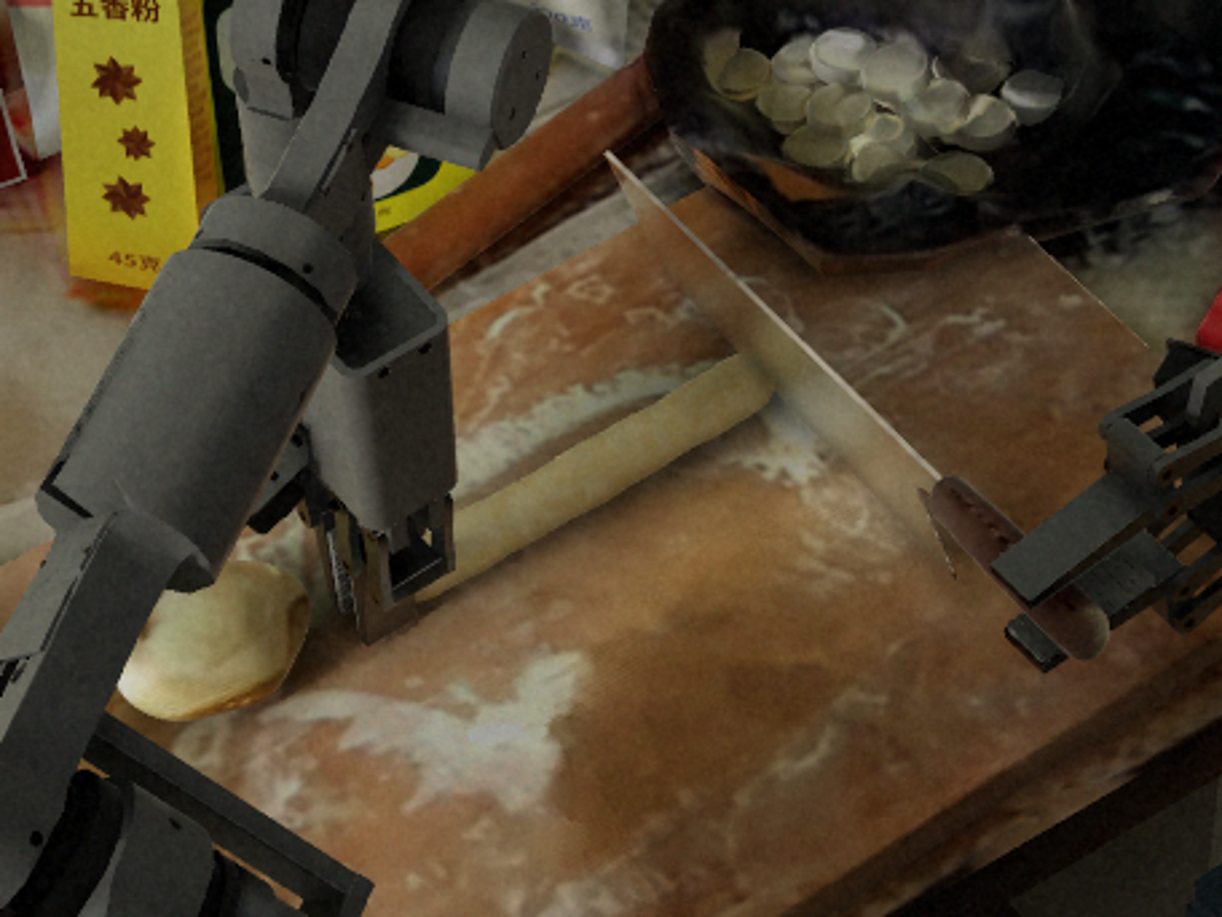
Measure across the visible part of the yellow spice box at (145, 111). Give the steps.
Physical span ≈ 6.3 cm
Opposite edges: (59, 117), (208, 107)
Apparent span = √((208 - 59)² + (117 - 107)²) = 149 px
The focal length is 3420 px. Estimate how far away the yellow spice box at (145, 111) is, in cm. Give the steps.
Distance from the camera = focal length · physical span / apparent span = 3420 · 6.3 / 149 = 144.6 cm
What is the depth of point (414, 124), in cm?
105.7
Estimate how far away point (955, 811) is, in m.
1.301
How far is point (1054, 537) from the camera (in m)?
1.221
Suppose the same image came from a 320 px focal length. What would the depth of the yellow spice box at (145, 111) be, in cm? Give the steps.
Distance from the camera = focal length · physical span / apparent span = 320 · 6.3 / 149 = 13.5 cm
